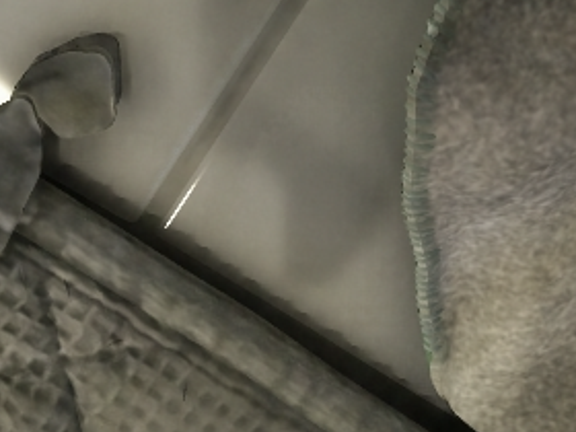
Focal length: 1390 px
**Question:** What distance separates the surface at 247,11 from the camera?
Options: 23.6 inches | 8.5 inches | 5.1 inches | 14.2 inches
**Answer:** 8.5 inches

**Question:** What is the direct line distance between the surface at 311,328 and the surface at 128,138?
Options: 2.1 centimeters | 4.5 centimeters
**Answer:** 4.5 centimeters

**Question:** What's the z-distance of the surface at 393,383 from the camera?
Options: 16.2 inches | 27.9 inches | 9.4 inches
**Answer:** 9.4 inches

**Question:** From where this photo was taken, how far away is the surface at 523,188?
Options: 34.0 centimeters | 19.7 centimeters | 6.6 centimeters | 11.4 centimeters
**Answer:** 19.7 centimeters

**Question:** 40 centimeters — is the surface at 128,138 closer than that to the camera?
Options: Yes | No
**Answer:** Yes

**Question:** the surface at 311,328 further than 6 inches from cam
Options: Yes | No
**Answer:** Yes

